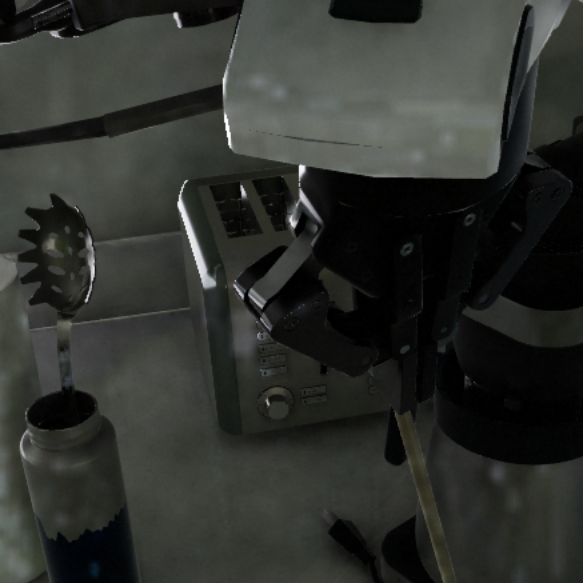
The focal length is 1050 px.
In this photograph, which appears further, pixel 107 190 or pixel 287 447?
pixel 107 190

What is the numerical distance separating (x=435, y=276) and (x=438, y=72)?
15.4 cm

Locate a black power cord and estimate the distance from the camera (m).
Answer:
(348,538), 0.916 m

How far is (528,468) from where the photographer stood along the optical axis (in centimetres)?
74.0

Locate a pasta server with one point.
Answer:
(40, 238)

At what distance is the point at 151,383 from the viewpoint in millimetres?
1182

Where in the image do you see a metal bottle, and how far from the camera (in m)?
(99,559), 0.821 m

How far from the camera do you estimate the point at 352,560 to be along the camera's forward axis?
3.015ft

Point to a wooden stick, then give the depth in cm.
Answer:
(427,508), 45.8 cm

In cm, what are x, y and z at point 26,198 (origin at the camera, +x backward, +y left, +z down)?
(-122.8, 31.0, -10.9)

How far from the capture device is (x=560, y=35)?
1.257m

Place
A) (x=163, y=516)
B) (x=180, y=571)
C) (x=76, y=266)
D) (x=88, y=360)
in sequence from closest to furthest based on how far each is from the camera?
(x=76, y=266), (x=180, y=571), (x=163, y=516), (x=88, y=360)

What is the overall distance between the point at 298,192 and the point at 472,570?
486mm

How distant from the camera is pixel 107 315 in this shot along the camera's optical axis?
1.308 m

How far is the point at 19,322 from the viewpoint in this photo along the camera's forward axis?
830 millimetres

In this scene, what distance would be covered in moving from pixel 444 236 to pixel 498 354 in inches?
14.44

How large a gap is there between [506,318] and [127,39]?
0.671 meters

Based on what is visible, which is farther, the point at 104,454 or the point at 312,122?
the point at 104,454

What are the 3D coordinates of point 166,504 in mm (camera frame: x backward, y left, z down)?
(-998, 120, 203)

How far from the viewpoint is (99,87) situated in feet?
3.882

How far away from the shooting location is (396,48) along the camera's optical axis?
0.235 meters
